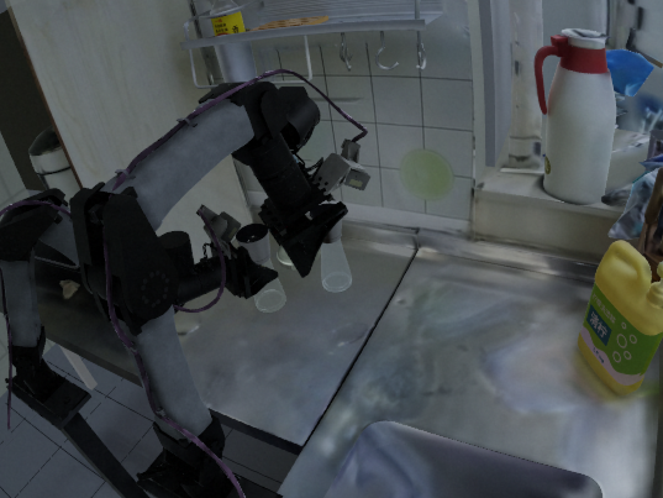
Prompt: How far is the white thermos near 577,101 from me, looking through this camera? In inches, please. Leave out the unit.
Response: 29.2

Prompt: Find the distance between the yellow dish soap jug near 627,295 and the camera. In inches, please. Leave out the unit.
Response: 24.3

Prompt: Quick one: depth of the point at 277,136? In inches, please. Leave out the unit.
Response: 23.3

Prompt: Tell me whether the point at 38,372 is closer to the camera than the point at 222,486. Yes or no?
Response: no

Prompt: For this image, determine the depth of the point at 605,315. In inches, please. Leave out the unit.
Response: 26.4

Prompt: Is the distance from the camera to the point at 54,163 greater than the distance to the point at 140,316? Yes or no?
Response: yes

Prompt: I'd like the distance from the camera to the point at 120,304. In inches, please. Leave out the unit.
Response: 17.1

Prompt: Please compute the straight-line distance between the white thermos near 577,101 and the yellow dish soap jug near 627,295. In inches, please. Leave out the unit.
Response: 13.4

